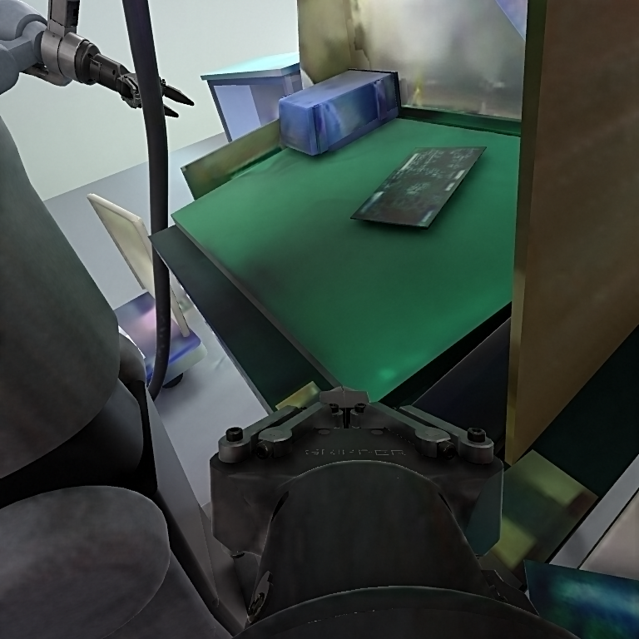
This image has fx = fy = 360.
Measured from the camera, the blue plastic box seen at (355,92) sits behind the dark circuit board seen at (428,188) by 6 inches.
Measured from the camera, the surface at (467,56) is 20 inches away.
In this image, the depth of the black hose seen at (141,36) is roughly 19 inches.
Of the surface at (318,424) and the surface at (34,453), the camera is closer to the surface at (318,424).
